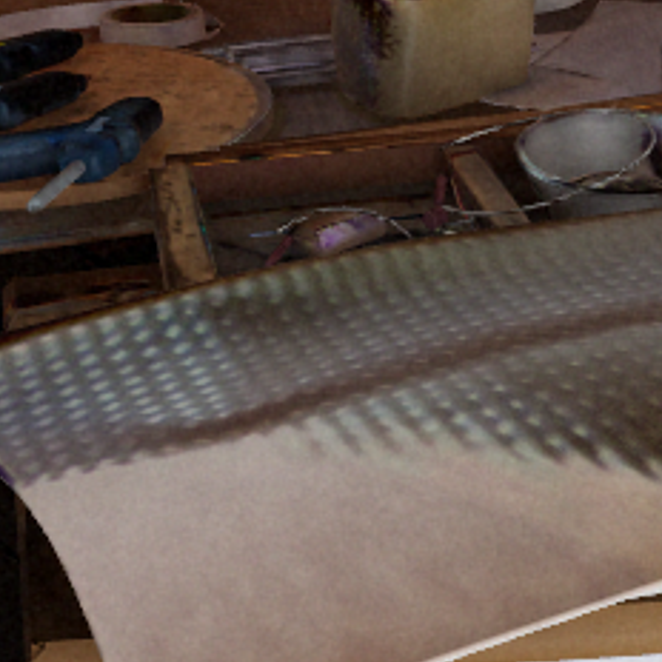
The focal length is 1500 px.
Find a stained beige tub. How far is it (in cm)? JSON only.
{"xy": [483, 29], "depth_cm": 130.1}
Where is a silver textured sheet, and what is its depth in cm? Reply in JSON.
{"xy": [529, 435], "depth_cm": 66.0}
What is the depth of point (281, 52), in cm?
138.8
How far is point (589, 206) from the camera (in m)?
1.00
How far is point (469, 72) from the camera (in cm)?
130.5
